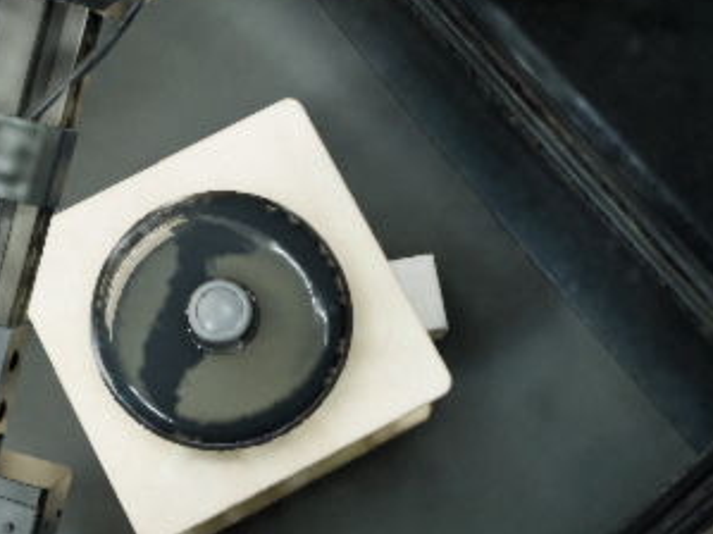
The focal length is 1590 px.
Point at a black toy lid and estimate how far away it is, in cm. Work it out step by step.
Pixel: (256, 361)
Endpoints: (88, 321), (352, 321)
Size in the image = 352 − 88 = 264 px
Actual size ≈ 11.4 cm
Distance = focal length × actual size ÷ size in the image = 1590 × 11.4 ÷ 264 = 68.7 cm
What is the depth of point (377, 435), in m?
0.783
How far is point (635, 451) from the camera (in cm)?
79.2
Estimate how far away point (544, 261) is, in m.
0.814
